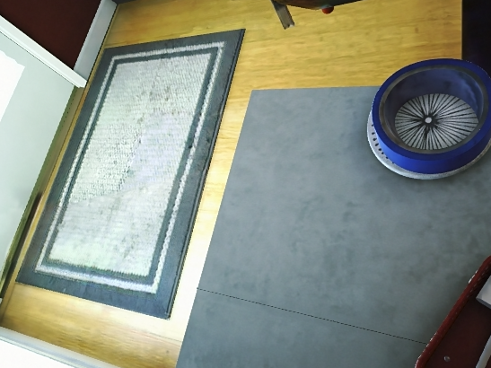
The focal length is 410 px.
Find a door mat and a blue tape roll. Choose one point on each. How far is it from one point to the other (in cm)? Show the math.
Door mat: pixel (175, 93), depth ≈ 162.0 cm
Blue tape roll: pixel (456, 80), depth ≈ 34.1 cm
Gap across the image ≈ 56.1 cm
Depth gap = 162.0 - 34.1 = 127.9 cm
Total distance = sqrt(gap across the image^2 + depth gap^2) = sqrt(56.1^2 + 127.9^2) = 139.7 cm
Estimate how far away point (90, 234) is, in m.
1.531
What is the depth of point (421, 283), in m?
0.316
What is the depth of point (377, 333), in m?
0.316
